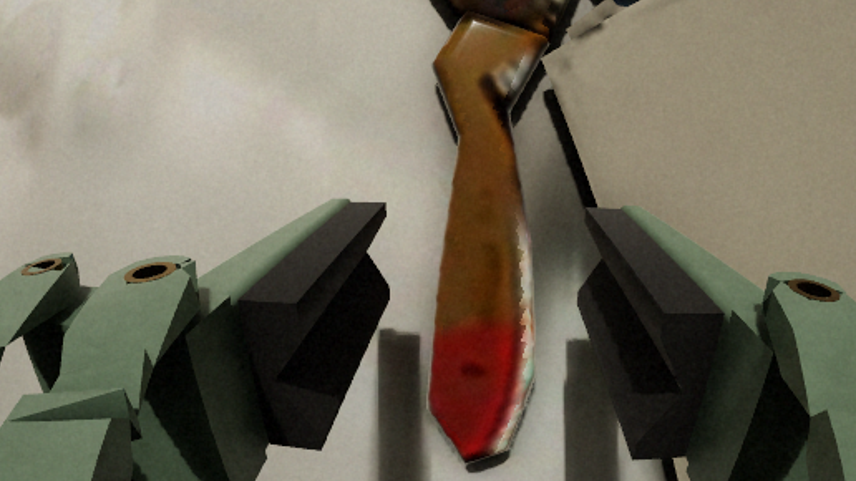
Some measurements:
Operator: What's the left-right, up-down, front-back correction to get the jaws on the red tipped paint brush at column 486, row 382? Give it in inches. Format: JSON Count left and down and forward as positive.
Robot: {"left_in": 0.0, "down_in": 1.6, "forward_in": 0.5}
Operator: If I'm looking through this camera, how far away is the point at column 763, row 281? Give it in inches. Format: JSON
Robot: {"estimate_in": 5.0}
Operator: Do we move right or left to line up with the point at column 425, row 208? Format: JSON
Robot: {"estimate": "left"}
